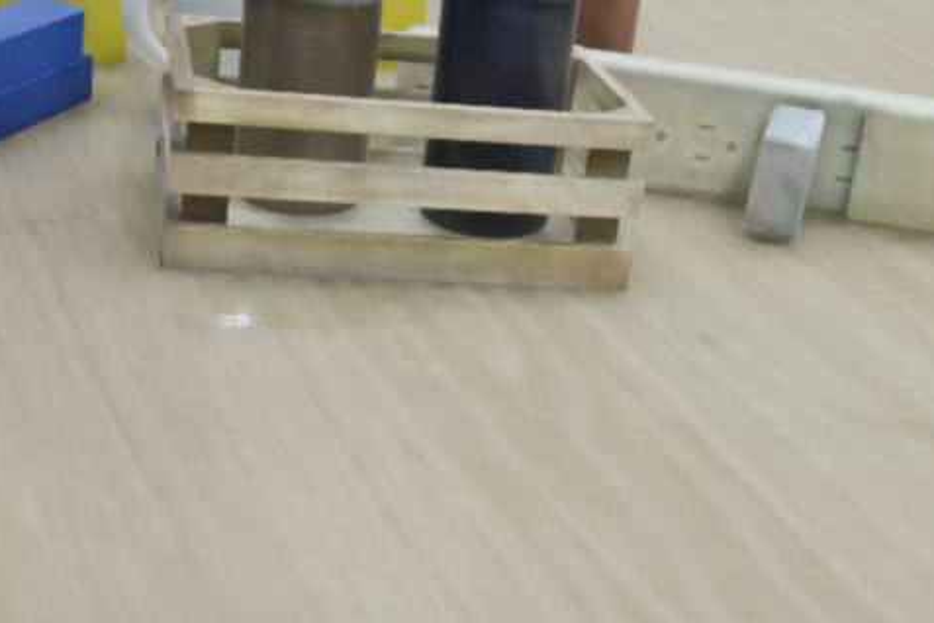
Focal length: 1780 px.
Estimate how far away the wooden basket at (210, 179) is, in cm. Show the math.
True size ≈ 16.2 cm
Edge pixels: (156, 140), (640, 177)
Size in the image = √((640 − 156)² + (177 − 140)²) = 485 px
Depth = focal length × true size ÷ size in the image = 1780 × 16.2 ÷ 485 = 59.5 cm
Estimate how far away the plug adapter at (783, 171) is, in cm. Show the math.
True size ≈ 2.1 cm
Edge pixels: (755, 165), (810, 178)
Size in the image = √((810 − 755)² + (178 − 165)²) = 57 px
Depth = focal length × true size ÷ size in the image = 1780 × 2.1 ÷ 57 = 65.6 cm
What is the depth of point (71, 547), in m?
0.406
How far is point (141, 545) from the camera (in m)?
0.410
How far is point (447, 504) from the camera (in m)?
0.449
